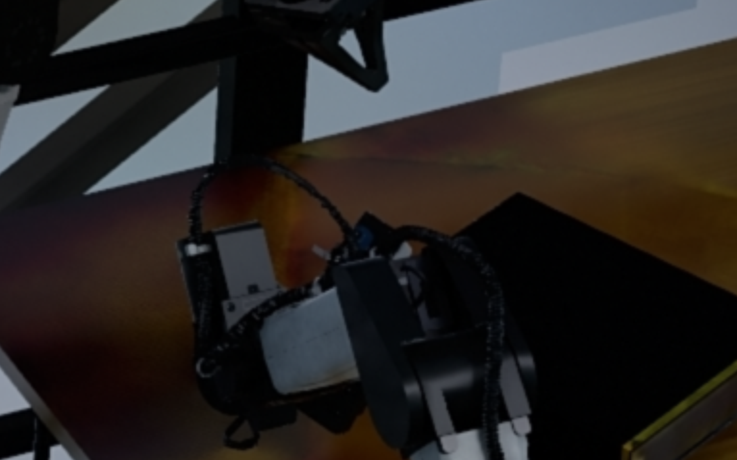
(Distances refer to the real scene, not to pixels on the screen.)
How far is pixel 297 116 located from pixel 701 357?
1.873ft

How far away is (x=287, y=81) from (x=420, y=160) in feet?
0.552

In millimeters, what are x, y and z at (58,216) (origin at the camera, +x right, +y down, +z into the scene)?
(-235, -10, 3750)

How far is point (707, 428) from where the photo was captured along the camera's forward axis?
3.516 meters

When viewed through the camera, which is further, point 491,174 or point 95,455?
point 491,174

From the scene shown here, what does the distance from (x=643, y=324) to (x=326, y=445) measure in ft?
0.808

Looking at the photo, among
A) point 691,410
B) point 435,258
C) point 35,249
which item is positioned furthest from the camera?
point 35,249

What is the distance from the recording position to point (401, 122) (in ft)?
12.766

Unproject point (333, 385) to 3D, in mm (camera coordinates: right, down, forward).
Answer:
(-23, 104, 3293)

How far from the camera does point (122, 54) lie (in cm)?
385.1

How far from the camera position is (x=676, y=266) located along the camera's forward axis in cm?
374.6

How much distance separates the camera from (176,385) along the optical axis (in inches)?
140.85

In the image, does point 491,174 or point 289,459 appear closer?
point 289,459

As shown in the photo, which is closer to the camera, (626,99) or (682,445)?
(682,445)

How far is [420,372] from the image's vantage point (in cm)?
305.6

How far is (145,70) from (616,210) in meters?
0.387

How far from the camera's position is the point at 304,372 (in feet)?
10.631

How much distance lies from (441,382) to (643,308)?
54.3 centimetres

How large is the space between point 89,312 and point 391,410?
24.35 inches

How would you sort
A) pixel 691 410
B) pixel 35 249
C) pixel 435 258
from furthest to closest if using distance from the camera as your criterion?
pixel 35 249 → pixel 691 410 → pixel 435 258

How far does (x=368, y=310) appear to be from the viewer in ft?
10.087

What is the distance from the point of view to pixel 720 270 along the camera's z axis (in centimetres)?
374.6

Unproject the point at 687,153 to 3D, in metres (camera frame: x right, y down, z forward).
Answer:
(0.251, -0.060, 3.880)
